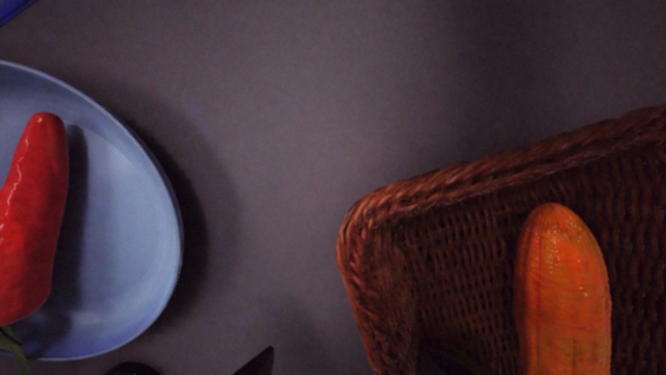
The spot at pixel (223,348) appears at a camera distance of 214 mm.
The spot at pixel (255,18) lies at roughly 158 mm from the camera.
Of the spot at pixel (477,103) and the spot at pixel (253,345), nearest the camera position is the spot at pixel (477,103).
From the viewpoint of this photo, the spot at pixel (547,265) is 146 mm away.
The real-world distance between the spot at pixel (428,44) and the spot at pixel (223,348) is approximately 279 mm.
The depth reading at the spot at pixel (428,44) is 163 mm.
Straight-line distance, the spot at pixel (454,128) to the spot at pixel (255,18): 148 mm.
